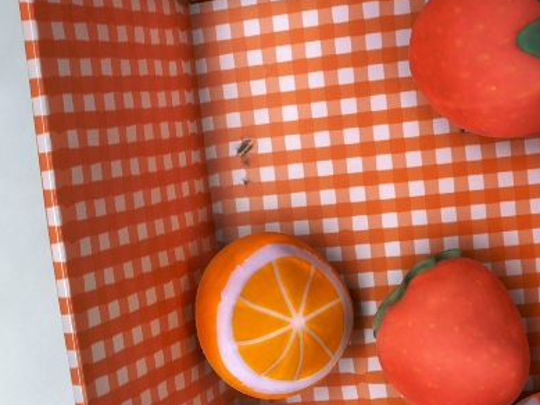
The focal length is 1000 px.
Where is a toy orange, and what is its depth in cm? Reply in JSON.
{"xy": [290, 323], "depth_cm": 33.2}
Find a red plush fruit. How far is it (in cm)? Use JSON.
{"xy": [450, 340], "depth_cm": 31.8}
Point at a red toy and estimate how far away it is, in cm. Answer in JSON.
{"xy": [505, 70], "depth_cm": 30.7}
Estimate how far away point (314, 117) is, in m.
0.358
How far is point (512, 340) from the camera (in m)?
0.323
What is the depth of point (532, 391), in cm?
36.0
